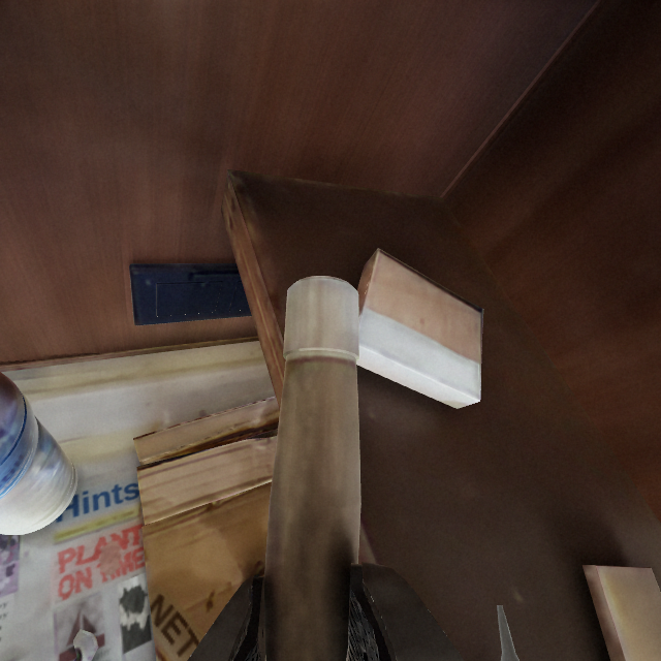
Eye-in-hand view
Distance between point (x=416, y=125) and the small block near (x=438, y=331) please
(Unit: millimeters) 156 mm.
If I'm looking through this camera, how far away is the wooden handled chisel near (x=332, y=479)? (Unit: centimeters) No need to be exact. 9 cm.
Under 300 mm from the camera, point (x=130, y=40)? Yes.
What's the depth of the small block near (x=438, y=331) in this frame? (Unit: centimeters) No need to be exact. 17 cm.
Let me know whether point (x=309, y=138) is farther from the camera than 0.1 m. Yes.
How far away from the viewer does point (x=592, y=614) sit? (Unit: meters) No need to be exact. 0.16 m.
